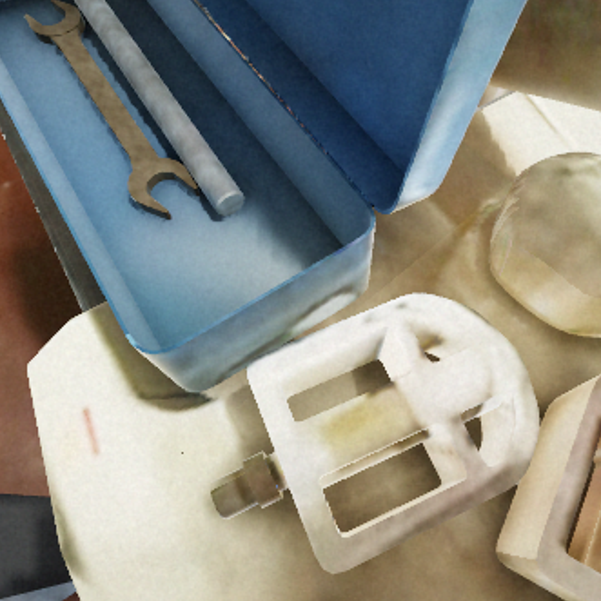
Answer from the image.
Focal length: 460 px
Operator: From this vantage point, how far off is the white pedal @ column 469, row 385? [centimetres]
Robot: 14.0
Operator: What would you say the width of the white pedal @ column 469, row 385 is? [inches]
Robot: 2.6
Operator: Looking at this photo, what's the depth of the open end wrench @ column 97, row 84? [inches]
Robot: 9.0
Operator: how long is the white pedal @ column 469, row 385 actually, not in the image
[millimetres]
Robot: 104
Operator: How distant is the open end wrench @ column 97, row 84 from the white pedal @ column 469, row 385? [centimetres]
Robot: 22.8
